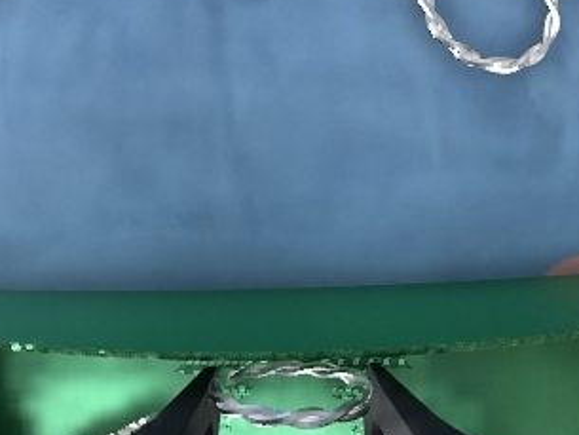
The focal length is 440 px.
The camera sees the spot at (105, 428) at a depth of 5.2 inches.
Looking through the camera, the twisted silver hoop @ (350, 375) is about 4.3 inches away.
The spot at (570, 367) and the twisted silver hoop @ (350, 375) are 3.1 inches apart.
